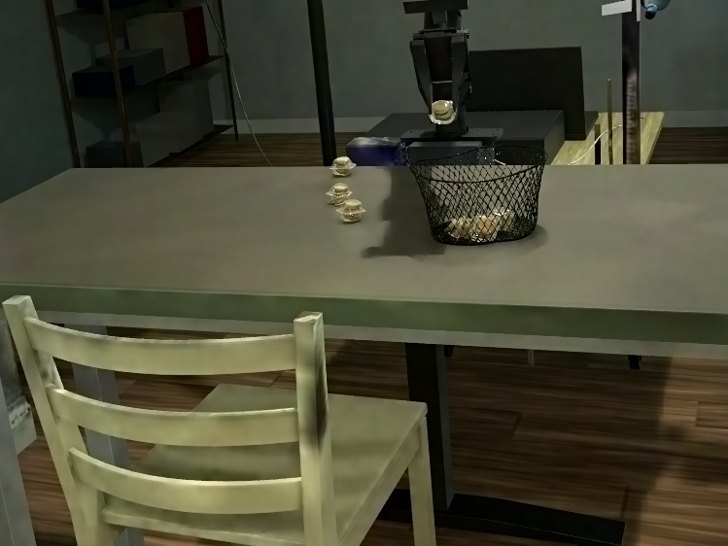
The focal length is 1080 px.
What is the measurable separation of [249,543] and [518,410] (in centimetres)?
167.2

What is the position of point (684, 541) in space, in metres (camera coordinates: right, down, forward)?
(0.693, 0.581, 2.398)

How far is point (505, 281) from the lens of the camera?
1.42 m

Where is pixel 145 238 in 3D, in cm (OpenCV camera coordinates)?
(-35.4, -5.6, 173.8)

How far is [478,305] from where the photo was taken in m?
1.36

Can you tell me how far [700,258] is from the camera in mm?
1436

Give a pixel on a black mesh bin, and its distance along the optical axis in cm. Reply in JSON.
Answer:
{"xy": [525, 234], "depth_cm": 157.4}

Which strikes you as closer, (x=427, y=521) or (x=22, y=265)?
(x=22, y=265)

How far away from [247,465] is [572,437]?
1.44 metres

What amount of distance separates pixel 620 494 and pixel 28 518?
1.36 metres

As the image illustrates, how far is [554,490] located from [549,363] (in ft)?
2.30

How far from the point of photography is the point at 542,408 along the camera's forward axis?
9.900 ft

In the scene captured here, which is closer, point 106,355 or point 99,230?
point 106,355

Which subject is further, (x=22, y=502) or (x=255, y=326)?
(x=22, y=502)

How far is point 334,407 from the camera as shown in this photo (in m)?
1.77

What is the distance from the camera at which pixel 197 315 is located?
1.50 meters

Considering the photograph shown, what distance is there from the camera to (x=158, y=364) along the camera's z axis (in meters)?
1.28

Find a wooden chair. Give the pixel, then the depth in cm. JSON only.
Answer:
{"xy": [250, 458], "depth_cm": 163.5}

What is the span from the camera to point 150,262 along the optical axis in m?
1.62
